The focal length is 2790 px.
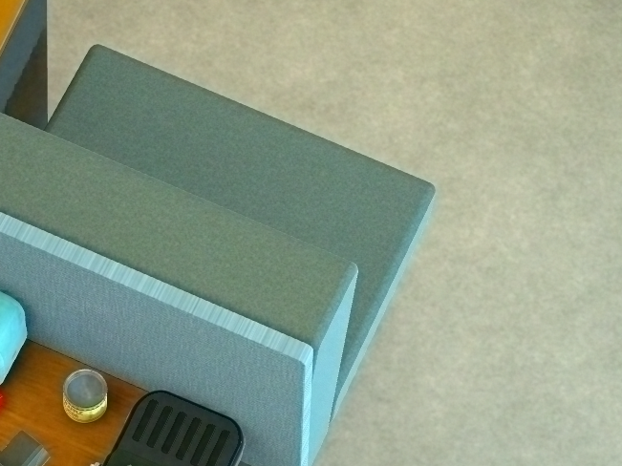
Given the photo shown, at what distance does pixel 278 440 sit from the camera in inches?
165.27

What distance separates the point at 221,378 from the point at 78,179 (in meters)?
0.360

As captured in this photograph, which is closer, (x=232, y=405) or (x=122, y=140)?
(x=232, y=405)

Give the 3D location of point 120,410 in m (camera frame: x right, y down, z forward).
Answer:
(-0.287, 0.268, 4.218)

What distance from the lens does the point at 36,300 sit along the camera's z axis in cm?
413.7

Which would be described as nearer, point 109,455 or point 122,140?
point 109,455

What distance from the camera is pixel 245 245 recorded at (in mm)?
4026

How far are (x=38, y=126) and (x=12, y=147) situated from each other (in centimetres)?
105.1

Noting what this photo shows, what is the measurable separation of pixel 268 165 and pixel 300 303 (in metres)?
0.783

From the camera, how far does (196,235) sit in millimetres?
4027

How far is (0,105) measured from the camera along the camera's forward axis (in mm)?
4741

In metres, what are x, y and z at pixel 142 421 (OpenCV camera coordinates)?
(-0.251, 0.282, 4.164)

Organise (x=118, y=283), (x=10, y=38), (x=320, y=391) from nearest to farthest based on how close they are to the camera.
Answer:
(x=118, y=283)
(x=320, y=391)
(x=10, y=38)

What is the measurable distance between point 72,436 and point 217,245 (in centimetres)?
40.2

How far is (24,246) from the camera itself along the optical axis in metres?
3.999

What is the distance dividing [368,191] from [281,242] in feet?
2.349

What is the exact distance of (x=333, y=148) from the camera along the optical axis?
4768 millimetres

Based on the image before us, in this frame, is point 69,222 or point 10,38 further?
point 10,38

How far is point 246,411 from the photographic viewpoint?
13.632 feet

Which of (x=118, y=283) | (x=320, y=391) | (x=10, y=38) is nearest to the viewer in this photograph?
(x=118, y=283)

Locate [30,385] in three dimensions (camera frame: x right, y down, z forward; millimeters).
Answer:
(-426, 231, 4224)

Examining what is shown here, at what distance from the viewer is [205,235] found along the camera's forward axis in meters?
4.028

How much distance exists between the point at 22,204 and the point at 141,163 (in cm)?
71.3
